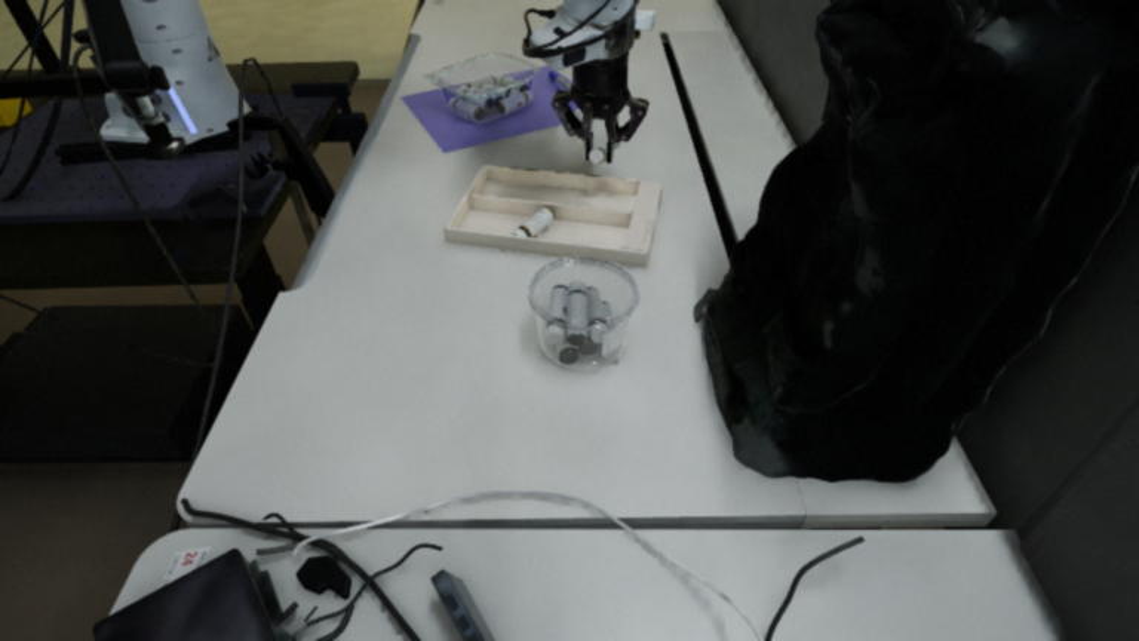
Measured from the camera, the closer of the wooden tray at pixel (487, 215) and the clear round tub at pixel (582, 352) is the clear round tub.
Seen from the camera, the clear plastic box at pixel (461, 85) lies at a depth of one hundred thirteen centimetres.
The real width of the clear plastic box at pixel (461, 85) is roughly nineteen centimetres.
